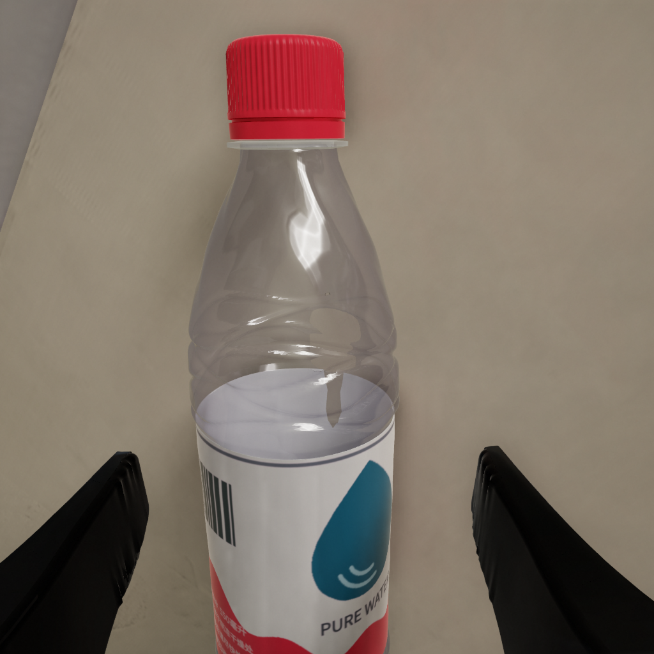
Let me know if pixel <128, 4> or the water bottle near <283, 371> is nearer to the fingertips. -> the water bottle near <283, 371>
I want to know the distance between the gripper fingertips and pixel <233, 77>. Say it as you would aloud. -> one hundred one millimetres
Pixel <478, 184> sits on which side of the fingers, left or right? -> right
